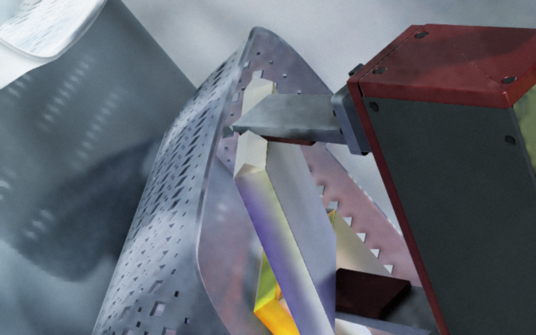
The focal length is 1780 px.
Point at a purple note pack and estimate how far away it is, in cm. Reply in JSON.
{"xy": [276, 166], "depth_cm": 71.4}
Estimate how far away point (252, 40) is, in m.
0.898
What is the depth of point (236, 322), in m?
0.848
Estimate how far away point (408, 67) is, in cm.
63.5
